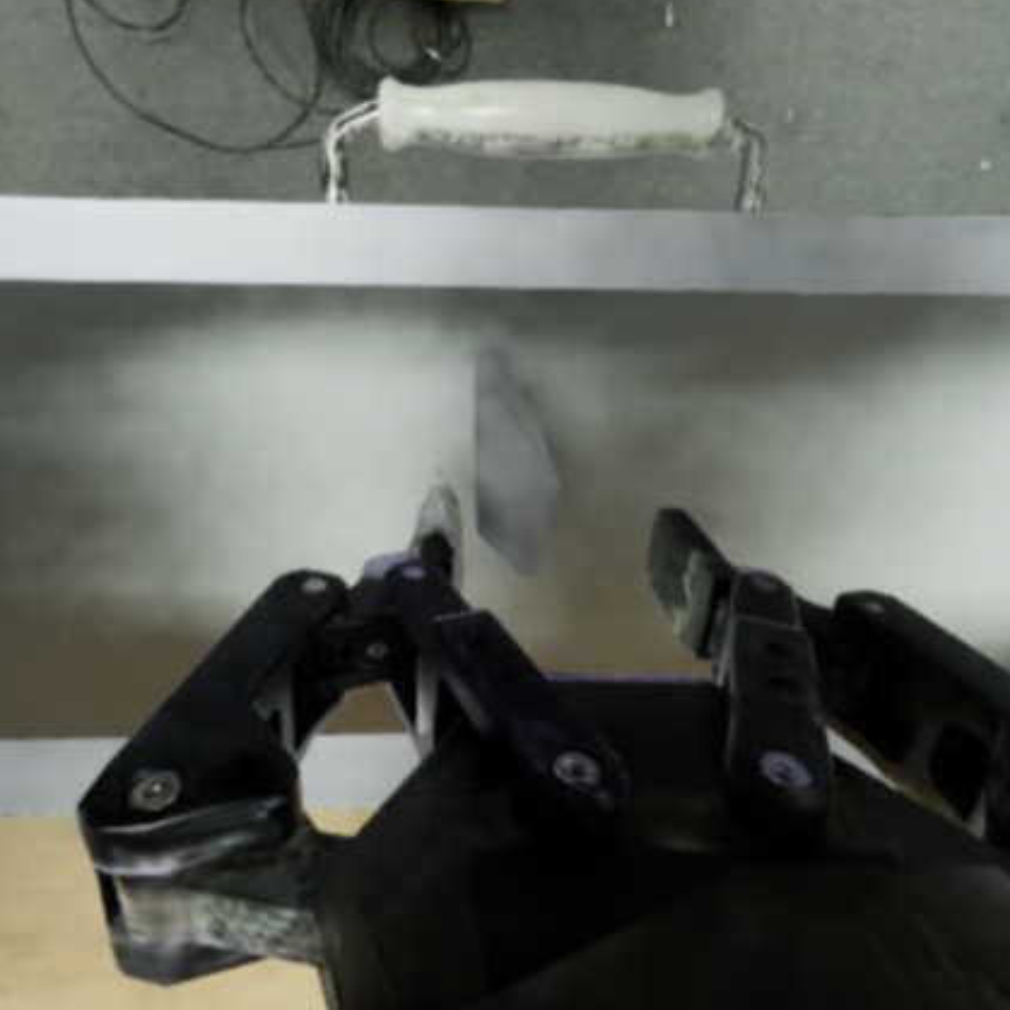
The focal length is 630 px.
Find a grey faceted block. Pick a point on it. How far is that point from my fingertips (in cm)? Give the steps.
Where the fingertips would meet: pixel (553, 536), depth ≈ 17.5 cm
Grey faceted block: pixel (524, 473), depth ≈ 19.1 cm
Forward = object depth − fingertip depth = 19.1 − 17.5 = 1.6 cm
Right of the fingertips ≈ -0.7 cm
Down from the fingertips ≈ -1.8 cm
Distance = √(forward² + right² + down²) = √(1.6² + (-0.7)² + (-1.8)²) = 2.5 cm
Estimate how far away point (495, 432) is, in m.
0.186
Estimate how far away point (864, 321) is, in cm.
26.1
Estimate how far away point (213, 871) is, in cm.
7.3
